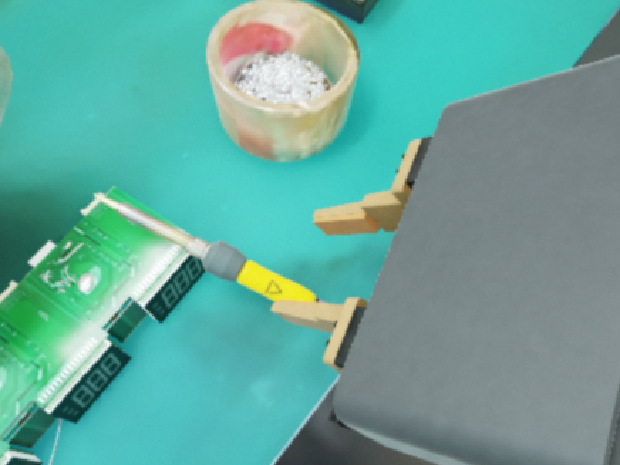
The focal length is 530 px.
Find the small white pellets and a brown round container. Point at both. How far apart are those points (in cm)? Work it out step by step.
Small white pellets: at (293, 86), depth ≈ 34.4 cm
Brown round container: at (250, 31), depth ≈ 34.7 cm
Gap across the image ≈ 4.6 cm
Depth gap = 34.7 − 34.4 = 0.3 cm
Straight-line distance = √(gap across the image² + depth gap²) = √(4.6² + 0.3²) = 4.6 cm
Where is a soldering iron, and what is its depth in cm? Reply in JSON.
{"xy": [272, 285], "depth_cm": 30.0}
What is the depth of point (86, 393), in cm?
28.7
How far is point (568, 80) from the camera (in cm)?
18.0
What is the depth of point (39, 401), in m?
0.271
